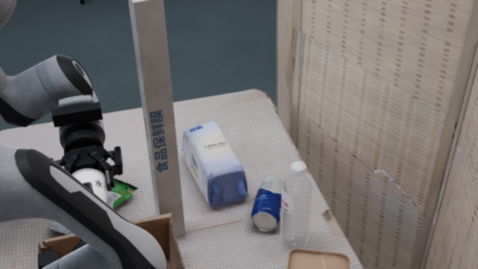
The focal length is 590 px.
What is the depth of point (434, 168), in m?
1.433
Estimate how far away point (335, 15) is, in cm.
150.1
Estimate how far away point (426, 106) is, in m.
1.380
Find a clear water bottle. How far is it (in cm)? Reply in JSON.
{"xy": [292, 229], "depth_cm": 119.1}
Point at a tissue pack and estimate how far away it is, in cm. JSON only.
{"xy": [199, 145], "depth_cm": 137.1}
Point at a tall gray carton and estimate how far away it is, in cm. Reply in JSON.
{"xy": [154, 40], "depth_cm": 100.0}
